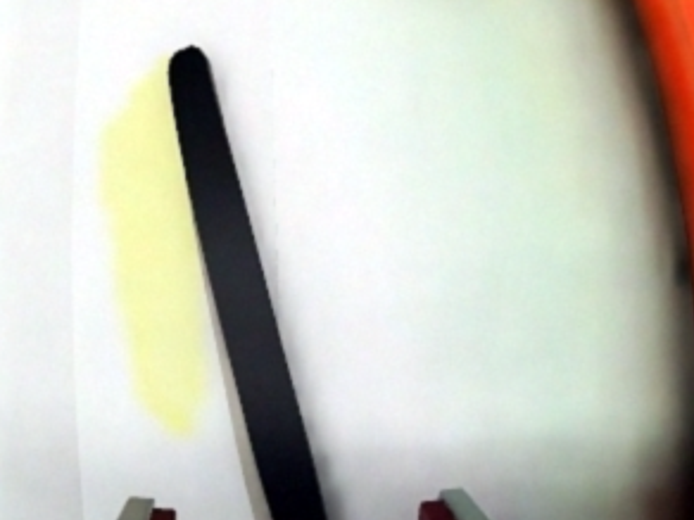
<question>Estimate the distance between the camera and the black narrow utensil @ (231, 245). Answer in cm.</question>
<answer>~14.3cm</answer>
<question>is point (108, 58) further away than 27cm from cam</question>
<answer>no</answer>
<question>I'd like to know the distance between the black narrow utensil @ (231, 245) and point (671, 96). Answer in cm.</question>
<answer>~10.5cm</answer>
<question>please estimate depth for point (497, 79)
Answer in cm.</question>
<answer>~13.7cm</answer>
